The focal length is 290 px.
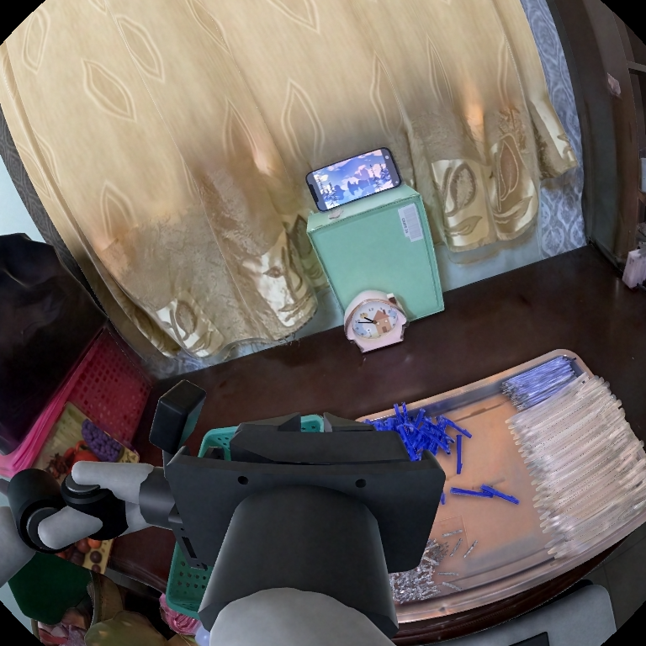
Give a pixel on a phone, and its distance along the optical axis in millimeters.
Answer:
(334, 184), 487 millimeters

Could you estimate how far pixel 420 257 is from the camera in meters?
0.498

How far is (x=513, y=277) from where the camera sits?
0.551 m

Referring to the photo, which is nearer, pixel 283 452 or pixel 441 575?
pixel 283 452

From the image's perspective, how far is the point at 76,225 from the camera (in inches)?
17.38

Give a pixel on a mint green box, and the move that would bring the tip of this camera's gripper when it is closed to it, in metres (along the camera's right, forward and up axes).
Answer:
(351, 252), offset (0.056, 0.300, 0.188)

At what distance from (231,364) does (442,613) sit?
2.153 ft

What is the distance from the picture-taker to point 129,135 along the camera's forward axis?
1.218 ft

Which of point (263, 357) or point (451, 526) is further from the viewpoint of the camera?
point (263, 357)

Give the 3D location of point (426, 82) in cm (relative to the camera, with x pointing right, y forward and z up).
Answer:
(15.3, 31.2, 35.5)

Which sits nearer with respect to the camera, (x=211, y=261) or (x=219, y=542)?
(x=219, y=542)

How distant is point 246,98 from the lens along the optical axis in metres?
0.376

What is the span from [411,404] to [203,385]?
505mm

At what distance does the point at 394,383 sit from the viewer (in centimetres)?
47.6

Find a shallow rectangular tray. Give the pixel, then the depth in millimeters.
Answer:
[486,578], 199 millimeters

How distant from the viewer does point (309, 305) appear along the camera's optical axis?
1.874 ft

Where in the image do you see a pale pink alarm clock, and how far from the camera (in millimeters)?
[379, 325], 529 millimeters

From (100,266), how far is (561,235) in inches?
42.36

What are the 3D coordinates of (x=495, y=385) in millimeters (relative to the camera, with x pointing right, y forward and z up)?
(253, 374, -92)

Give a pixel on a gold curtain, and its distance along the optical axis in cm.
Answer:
(483, 132), 40.5 cm

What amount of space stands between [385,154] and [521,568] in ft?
2.103

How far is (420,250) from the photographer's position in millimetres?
489
